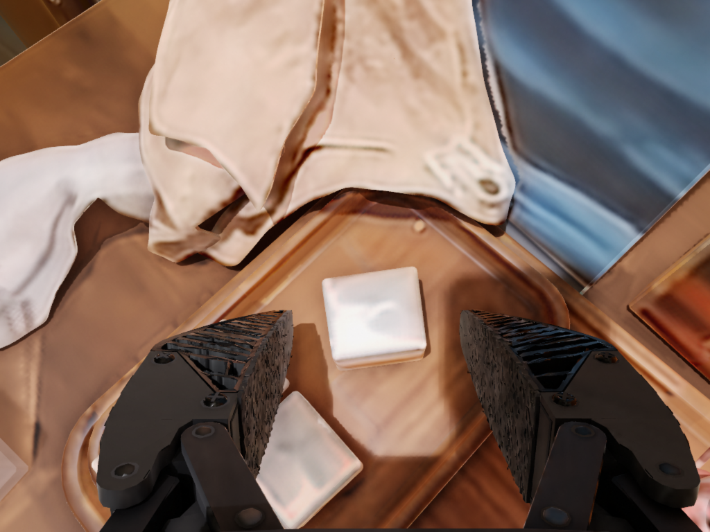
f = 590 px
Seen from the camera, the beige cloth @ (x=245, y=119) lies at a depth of 194 mm.
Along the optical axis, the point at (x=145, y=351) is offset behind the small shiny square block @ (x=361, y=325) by 35 mm.
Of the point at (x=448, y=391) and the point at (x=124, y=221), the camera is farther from the point at (x=124, y=221).
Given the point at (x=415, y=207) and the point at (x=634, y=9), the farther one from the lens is the point at (x=415, y=207).
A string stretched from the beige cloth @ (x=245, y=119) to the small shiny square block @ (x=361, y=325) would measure 78 mm.
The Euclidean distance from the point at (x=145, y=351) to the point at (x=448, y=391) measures 115 mm.
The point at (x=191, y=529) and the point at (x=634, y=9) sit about 156 mm from each other.
